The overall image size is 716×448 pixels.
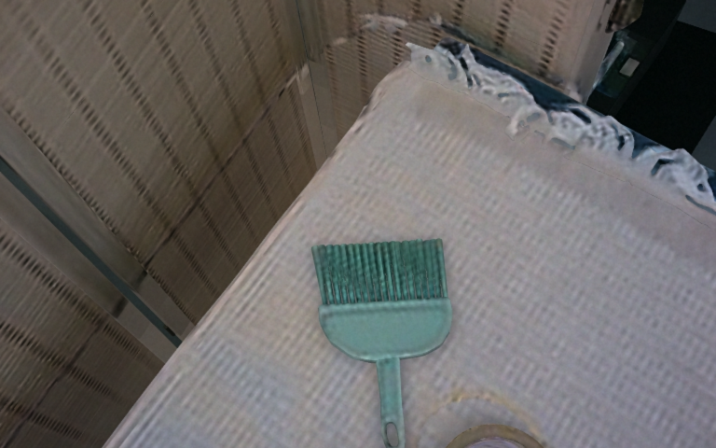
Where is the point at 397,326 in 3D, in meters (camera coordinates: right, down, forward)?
(0.035, 0.091, 0.679)

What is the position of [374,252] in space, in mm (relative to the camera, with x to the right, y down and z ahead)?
(15, 27, 711)

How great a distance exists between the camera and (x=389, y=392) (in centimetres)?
65.7

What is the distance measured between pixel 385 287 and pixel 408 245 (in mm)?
46

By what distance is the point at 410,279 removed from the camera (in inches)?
27.48

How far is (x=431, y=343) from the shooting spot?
26.41 inches

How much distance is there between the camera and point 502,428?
603 mm

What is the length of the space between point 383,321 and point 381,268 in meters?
0.052

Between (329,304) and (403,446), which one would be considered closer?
(403,446)

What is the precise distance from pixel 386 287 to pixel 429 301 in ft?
0.137

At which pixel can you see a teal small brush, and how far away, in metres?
[351, 334], 0.678 metres

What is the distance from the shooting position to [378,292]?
69.5 centimetres

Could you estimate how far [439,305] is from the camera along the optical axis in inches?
26.95

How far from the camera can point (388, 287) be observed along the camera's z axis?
0.700 m

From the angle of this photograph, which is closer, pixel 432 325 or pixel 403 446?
pixel 403 446

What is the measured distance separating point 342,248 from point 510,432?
22.6 centimetres

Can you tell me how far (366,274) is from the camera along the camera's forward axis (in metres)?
0.703
